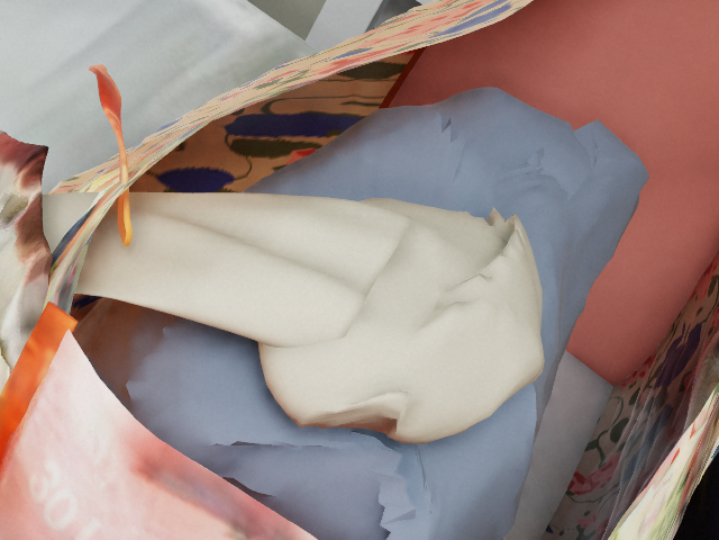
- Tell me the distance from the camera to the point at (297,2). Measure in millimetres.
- 1115 mm
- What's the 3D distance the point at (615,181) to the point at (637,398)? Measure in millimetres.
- 175 mm
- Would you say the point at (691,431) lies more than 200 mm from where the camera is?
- yes
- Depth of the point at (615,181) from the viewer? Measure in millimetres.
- 689 mm
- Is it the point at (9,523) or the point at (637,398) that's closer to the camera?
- the point at (9,523)
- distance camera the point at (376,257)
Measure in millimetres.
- 485 mm
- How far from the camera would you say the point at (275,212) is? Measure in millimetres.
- 491 mm
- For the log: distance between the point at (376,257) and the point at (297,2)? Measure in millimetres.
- 669 mm
